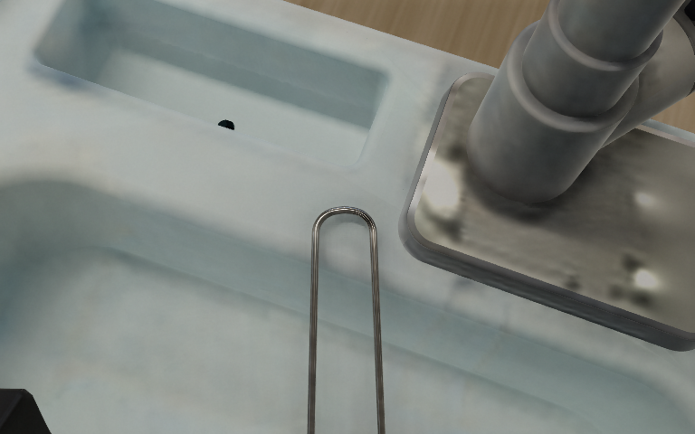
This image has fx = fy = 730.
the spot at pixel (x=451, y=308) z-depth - 18 cm
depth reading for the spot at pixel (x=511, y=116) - 15 cm
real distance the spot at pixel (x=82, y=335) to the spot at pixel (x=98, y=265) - 2 cm
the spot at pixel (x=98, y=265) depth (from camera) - 24 cm
